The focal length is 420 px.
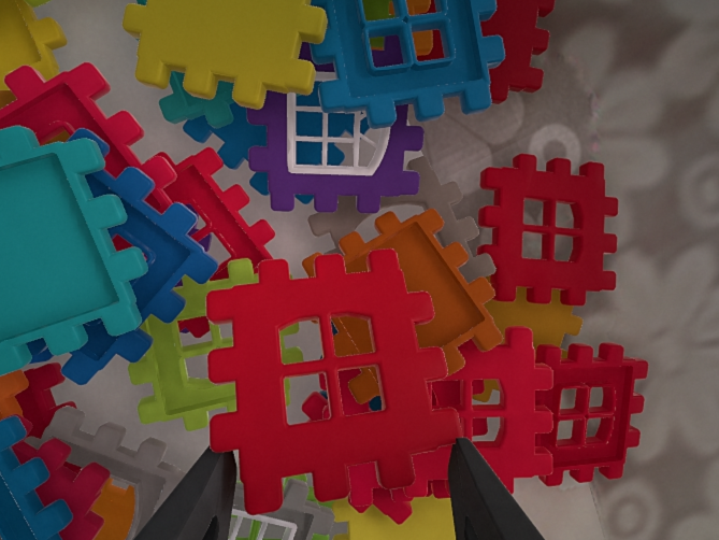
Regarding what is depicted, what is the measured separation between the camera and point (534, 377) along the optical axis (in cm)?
13.9

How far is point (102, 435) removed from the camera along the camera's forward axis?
0.438 feet

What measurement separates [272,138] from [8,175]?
0.07 m

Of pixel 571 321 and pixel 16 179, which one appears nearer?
pixel 16 179

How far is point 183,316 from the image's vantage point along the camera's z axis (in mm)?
133

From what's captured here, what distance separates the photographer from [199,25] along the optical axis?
0.365ft

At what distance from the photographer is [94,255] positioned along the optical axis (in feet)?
0.35

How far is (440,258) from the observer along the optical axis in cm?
14.2

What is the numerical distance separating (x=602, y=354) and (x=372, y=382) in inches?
3.95

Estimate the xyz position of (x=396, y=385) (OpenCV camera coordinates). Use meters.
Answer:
(0.008, 0.027, 0.099)

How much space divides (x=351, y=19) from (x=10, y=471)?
163 millimetres

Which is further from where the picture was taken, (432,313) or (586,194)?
(586,194)

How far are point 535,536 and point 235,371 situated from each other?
0.07 m

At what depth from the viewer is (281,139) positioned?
5.09 inches

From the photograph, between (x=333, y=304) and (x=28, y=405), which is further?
(x=28, y=405)

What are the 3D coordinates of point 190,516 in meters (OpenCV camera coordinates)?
(-0.029, 0.043, 0.073)

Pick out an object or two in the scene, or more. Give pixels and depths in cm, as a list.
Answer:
- red waffle block (258, 303): 10.1 cm
- yellow waffle block (254, 8): 11.0 cm
- purple waffle block (387, 164): 13.5 cm
- blue waffle block (355, 58): 11.9 cm
- teal waffle block (5, 210): 10.0 cm

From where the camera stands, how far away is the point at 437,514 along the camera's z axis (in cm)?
16.2
